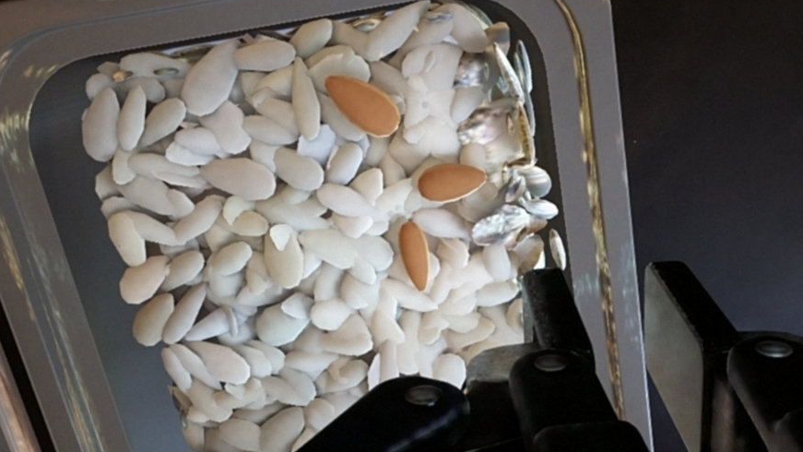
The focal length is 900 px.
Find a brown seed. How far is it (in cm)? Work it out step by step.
Pixel: (413, 254)
Edges: (407, 221), (423, 291)
Apparent size = sqrt((423 - 407)^2 + (291 - 221)^2) = 72 px
True size ≈ 1.8 cm
Depth = focal length * true size / apparent size = 900 * 1.8 / 72 = 22.5 cm
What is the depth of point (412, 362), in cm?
22.0
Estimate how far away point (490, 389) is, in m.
0.129
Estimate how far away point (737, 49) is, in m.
0.246
